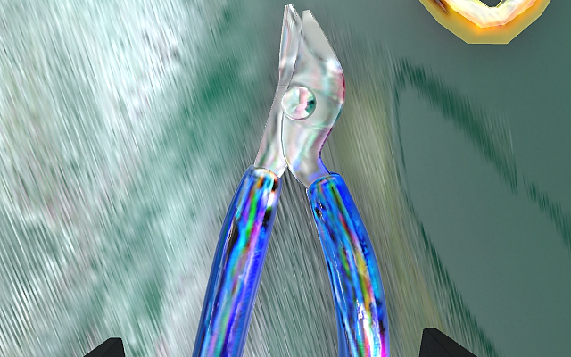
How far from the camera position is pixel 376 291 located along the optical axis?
0.121m

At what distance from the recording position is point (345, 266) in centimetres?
11.9

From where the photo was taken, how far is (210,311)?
123 mm

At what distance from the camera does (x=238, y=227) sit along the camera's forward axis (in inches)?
4.61

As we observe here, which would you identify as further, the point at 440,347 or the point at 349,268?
the point at 349,268

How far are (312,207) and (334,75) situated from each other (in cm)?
3.5

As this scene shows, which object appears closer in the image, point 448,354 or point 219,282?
point 448,354

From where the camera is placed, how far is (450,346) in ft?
0.306

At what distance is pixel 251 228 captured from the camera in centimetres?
11.7

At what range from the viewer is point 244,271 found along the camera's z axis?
0.119m

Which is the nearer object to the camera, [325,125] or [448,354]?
[448,354]

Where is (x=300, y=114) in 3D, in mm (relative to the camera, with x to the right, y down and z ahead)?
(4, -16, 110)

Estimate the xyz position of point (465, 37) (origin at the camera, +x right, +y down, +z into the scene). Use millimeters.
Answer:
(44, -34, 107)

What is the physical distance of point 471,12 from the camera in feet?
0.332

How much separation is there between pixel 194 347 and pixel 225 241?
0.036 meters

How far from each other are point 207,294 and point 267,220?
0.092 feet

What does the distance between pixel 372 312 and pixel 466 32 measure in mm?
77

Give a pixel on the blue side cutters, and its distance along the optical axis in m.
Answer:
(250, 213), 0.117 m
